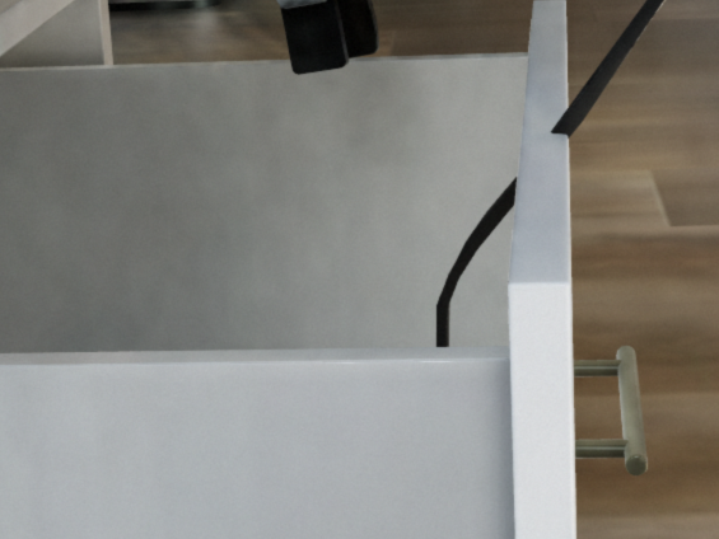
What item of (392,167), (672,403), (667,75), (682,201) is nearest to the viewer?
(392,167)

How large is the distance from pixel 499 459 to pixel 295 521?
0.204 feet

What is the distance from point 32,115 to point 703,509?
21.53 inches

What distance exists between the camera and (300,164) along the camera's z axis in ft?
3.473

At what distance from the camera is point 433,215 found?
1059 mm

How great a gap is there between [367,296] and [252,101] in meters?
0.119

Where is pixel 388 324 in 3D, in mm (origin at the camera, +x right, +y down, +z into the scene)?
(15, 29, 1078)

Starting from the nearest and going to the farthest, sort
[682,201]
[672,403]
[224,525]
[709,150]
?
[224,525], [672,403], [682,201], [709,150]

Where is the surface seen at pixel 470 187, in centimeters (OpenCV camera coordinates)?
(5.7, -4.2, 105.3)

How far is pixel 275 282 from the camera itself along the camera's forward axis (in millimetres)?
1077

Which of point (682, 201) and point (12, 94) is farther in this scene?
point (682, 201)

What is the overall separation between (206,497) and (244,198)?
48.4 centimetres

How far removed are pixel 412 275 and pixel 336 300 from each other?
0.140 feet

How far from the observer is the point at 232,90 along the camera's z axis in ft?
3.449

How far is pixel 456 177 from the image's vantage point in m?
1.053

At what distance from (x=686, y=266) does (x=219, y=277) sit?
2.899ft

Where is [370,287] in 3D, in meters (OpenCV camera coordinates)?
(0.006, 0.010, 1.073)

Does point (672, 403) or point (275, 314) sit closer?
point (275, 314)

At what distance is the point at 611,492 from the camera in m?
1.390

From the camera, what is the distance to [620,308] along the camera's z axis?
5.814 feet

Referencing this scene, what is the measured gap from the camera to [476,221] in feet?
3.471

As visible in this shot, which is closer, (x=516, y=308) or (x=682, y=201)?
(x=516, y=308)

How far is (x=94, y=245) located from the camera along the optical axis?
108.1cm
